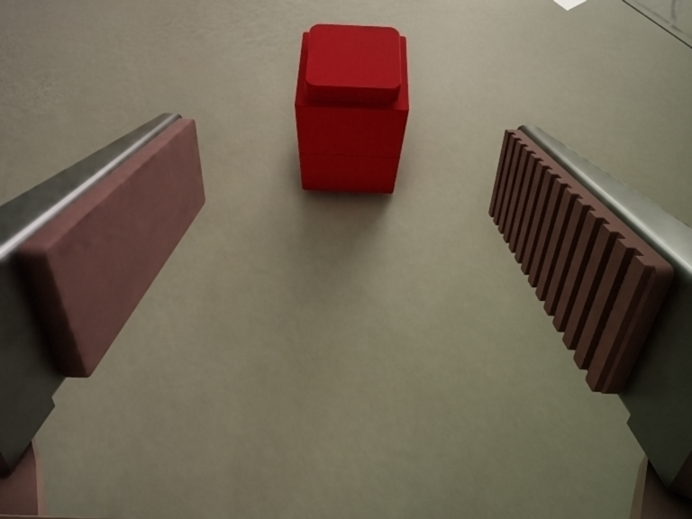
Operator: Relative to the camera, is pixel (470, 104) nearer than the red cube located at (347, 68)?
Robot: nope
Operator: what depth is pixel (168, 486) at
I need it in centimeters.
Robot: about 12.3 centimeters
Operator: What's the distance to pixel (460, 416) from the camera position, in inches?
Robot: about 5.2 inches
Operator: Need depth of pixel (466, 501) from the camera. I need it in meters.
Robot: about 0.122 meters
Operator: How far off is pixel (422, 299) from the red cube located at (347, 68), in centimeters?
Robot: about 7.2 centimeters
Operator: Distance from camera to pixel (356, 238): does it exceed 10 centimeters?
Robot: yep
